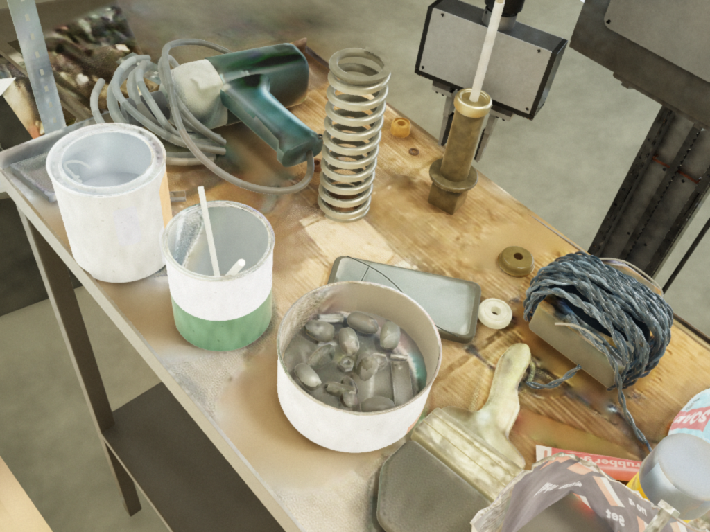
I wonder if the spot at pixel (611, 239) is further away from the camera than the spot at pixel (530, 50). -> yes
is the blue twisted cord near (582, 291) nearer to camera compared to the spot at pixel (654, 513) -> no
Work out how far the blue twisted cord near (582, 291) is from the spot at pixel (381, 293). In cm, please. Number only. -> 20.4
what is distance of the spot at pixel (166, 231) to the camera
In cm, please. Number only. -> 64.9
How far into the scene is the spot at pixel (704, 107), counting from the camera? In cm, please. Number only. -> 89.7
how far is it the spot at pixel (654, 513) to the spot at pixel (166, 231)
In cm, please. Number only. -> 46.8
